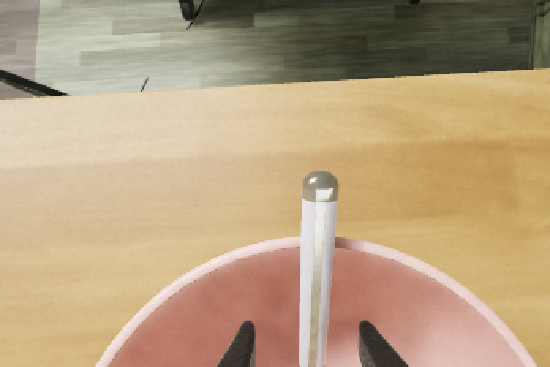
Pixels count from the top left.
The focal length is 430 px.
(1) Which way should the end effector shift to line up with the spot at (x=542, y=320), left or right?
Solution: Right.
(2) Forward distance along the approach axis, fingertips to the spot at (x=542, y=320) (cm)?
Solution: ~6.4 centimetres.
